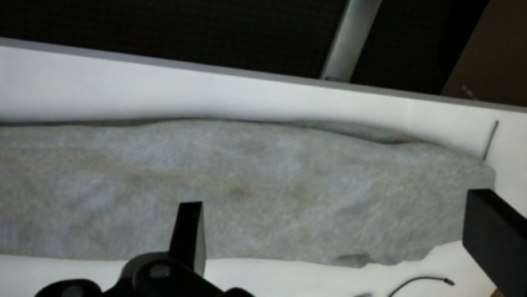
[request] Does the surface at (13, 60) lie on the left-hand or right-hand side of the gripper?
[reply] left
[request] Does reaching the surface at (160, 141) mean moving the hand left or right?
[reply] left
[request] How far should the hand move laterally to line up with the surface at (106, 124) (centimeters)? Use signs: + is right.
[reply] -18.0
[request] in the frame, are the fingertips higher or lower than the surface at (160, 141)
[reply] Lower
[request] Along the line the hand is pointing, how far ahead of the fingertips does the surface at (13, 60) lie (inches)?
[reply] 13.1
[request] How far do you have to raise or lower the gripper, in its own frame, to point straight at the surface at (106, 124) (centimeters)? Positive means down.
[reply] 7.5
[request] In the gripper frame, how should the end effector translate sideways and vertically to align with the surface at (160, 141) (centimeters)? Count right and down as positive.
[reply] [-11.9, 8.9]
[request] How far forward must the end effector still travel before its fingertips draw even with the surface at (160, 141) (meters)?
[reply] 0.345
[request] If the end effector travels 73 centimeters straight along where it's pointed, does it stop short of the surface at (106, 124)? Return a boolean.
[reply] False
